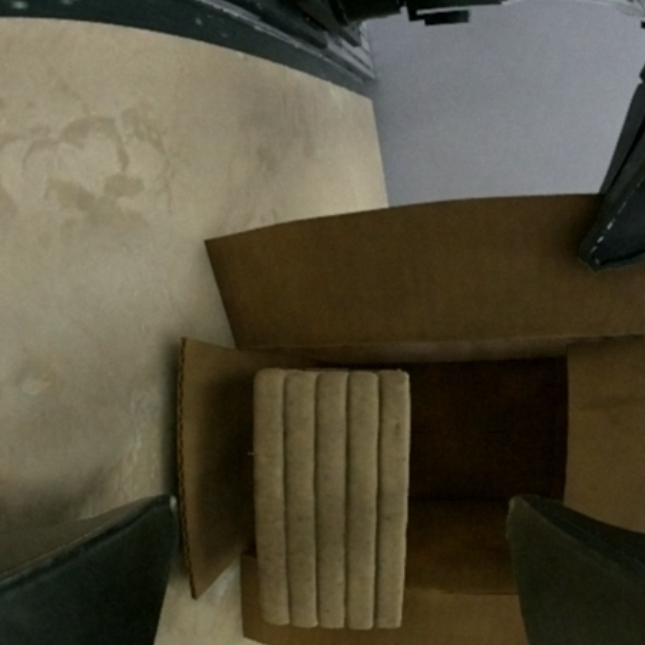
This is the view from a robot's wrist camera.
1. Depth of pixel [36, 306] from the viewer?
approximately 3.3 inches
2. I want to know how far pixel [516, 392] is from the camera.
approximately 9.5 inches
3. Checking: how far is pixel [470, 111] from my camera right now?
approximately 20.0 inches
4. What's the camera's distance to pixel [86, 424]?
approximately 3.9 inches
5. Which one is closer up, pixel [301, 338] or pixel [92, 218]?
pixel [92, 218]
